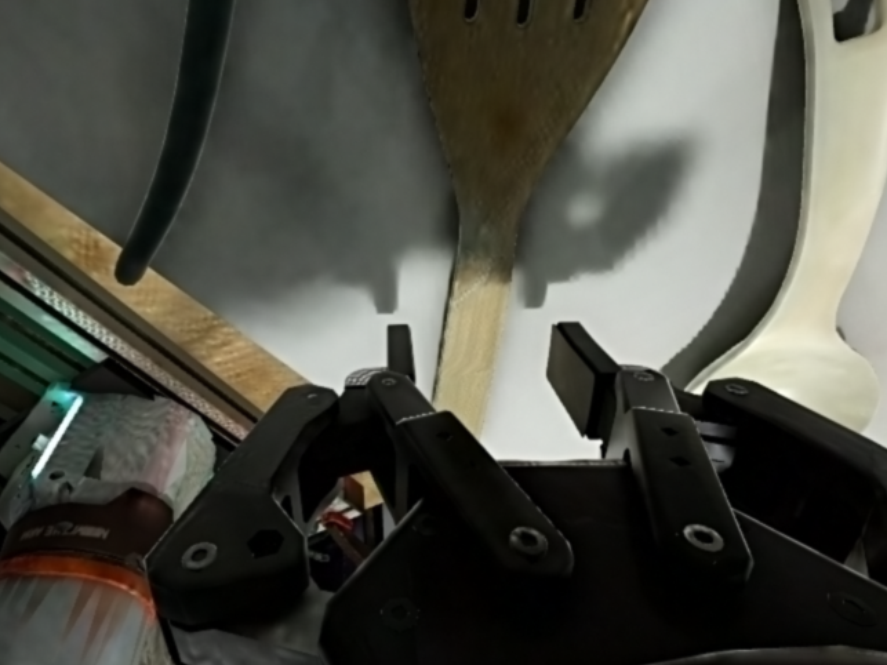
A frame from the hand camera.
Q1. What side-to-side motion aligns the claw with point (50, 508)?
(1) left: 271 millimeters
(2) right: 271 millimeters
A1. (1)

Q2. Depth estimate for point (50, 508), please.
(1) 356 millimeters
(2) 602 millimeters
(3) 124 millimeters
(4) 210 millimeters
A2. (1)

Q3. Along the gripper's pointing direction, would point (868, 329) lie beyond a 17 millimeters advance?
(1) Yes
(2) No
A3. (1)

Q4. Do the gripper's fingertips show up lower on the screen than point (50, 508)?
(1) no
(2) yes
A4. (1)

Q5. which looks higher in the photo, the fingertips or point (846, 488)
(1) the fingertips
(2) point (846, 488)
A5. (1)

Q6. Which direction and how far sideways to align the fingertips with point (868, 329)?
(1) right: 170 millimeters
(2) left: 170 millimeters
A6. (1)

